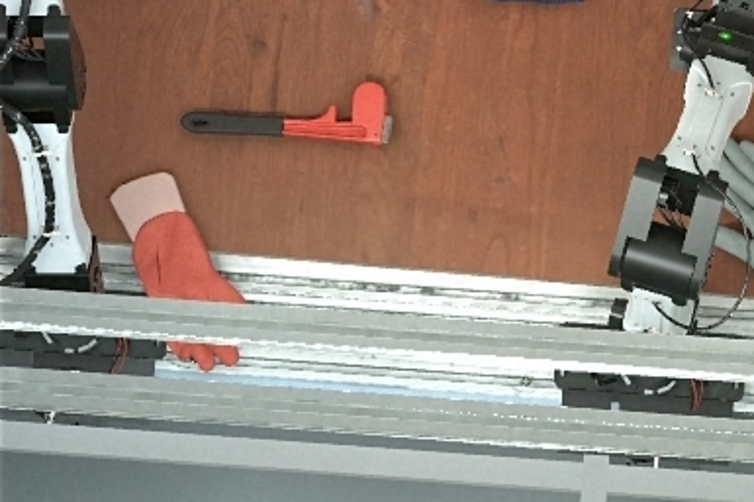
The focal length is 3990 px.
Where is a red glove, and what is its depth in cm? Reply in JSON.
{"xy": [151, 212], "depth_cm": 424.1}
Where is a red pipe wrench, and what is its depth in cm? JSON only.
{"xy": [373, 114], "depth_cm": 425.5}
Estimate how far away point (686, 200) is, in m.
3.84
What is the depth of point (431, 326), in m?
3.21
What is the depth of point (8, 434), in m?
3.23
